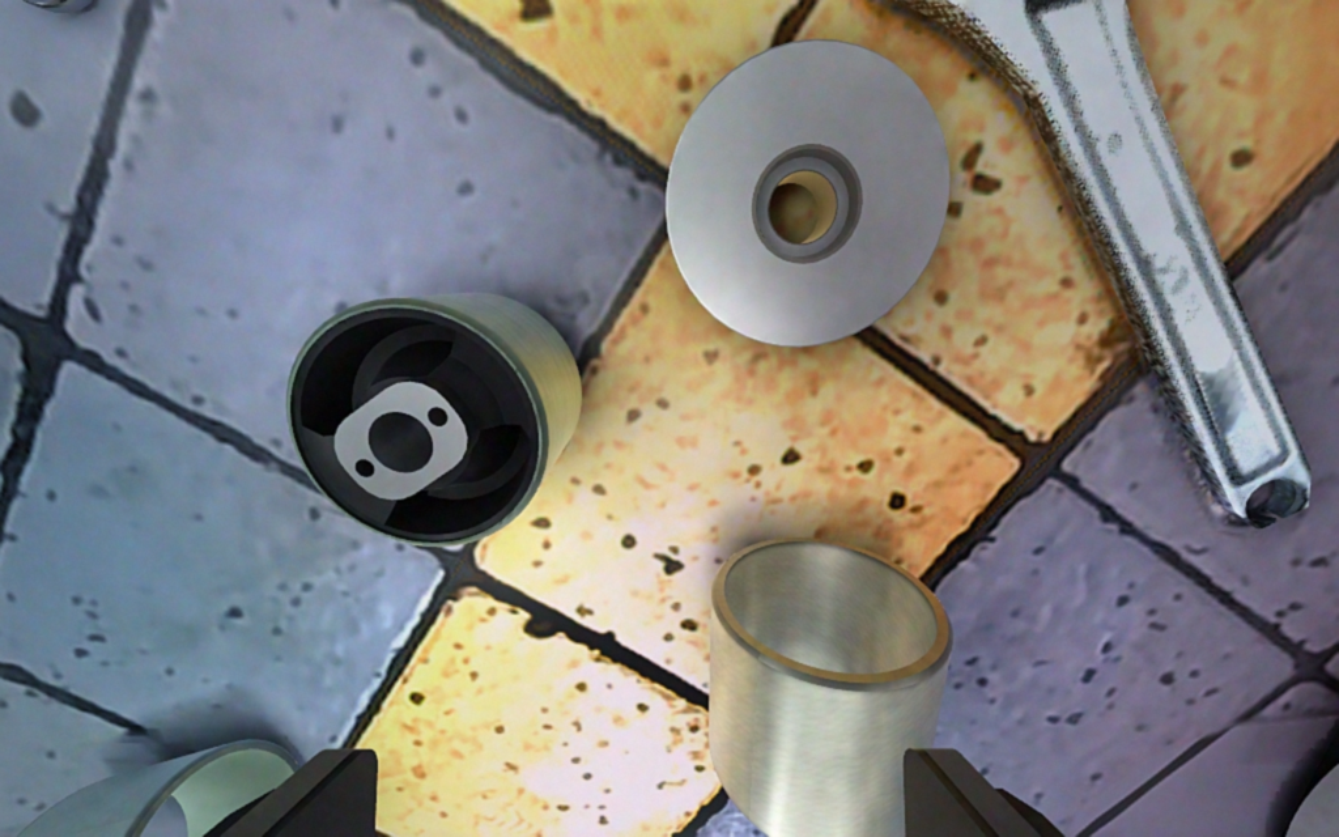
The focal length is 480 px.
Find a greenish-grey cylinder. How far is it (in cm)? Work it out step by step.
Location: (403, 423)
Opposite edges: (434, 295), (434, 546)
Apparent size = 546 - 295 = 251 px
True size ≈ 6.3 cm
Depth = focal length * true size / apparent size = 480 * 6.3 / 251 = 12.0 cm
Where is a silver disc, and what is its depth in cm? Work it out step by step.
Location: (807, 100)
Opposite edges: (707, 92), (907, 292)
Apparent size = sqrt((907 - 707)^2 + (292 - 92)^2) = 283 px
True size ≈ 7.5 cm
Depth = focal length * true size / apparent size = 480 * 7.5 / 283 = 12.7 cm
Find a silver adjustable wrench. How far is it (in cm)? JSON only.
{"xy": [1237, 399], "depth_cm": 15.4}
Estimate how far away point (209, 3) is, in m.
0.132
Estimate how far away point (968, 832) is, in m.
0.060
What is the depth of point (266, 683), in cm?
20.0
